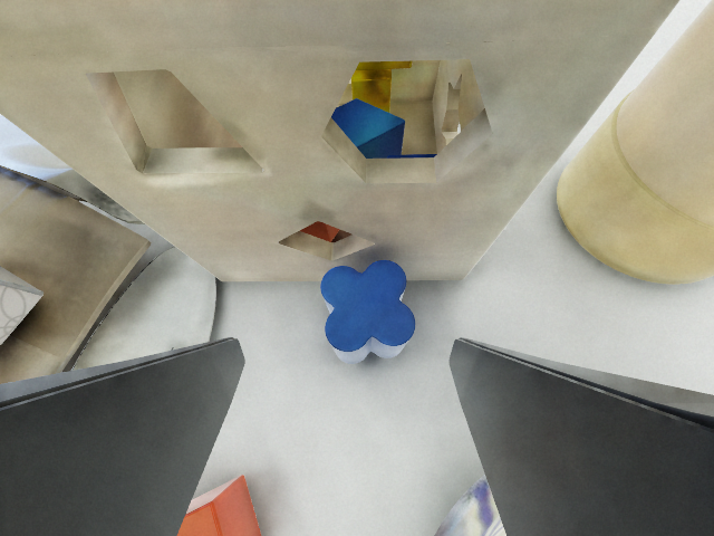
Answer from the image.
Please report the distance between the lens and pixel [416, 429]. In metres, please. 0.142 metres
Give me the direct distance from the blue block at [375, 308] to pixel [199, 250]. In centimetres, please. 8.3 centimetres
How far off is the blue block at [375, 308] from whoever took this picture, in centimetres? 12.4 centimetres
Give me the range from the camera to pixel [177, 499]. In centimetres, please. 6.5 centimetres
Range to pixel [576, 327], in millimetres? 157 millimetres
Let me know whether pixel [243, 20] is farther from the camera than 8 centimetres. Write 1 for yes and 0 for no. 0
